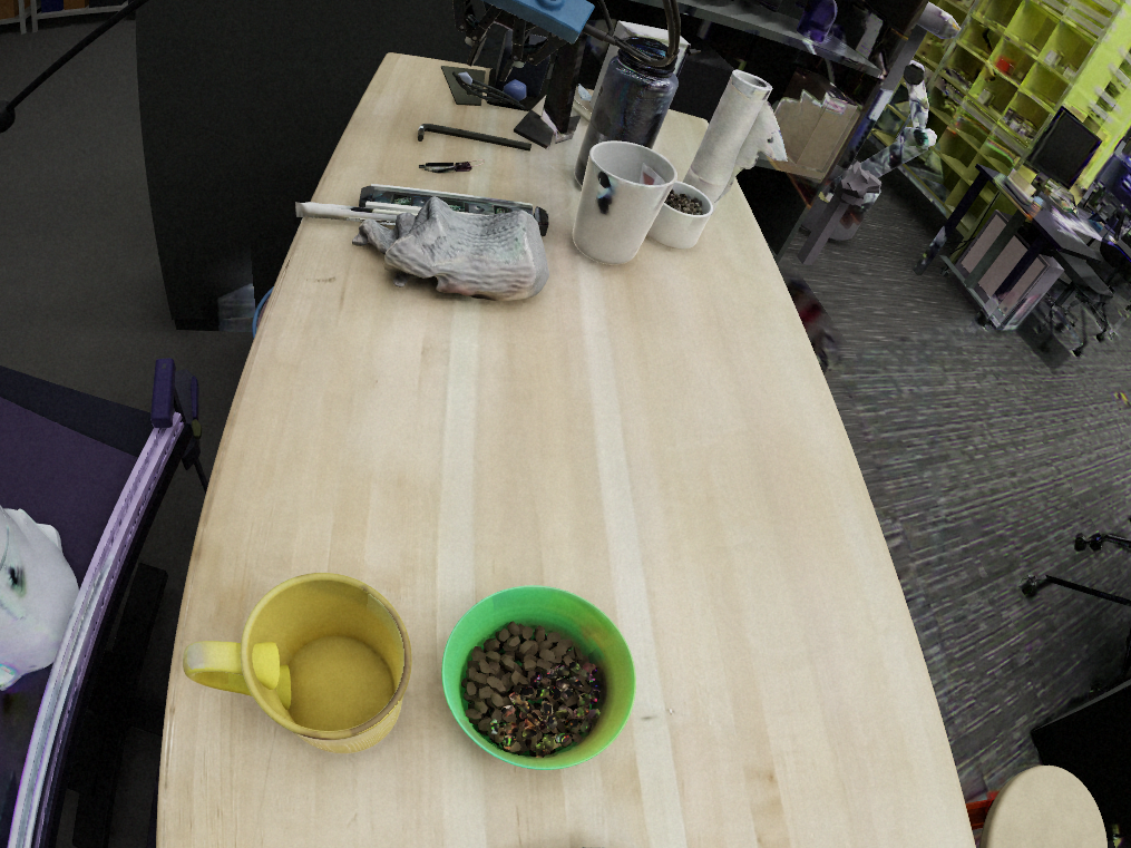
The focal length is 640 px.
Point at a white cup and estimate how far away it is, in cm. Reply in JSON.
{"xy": [613, 235], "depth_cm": 68.2}
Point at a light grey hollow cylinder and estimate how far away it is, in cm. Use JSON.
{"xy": [742, 124], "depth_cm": 76.8}
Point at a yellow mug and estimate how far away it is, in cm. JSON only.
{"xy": [321, 661], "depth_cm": 34.5}
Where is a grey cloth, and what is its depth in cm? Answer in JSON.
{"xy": [476, 245], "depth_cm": 59.1}
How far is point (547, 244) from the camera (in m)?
0.714
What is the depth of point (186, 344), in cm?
150.9
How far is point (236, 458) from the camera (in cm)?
42.0
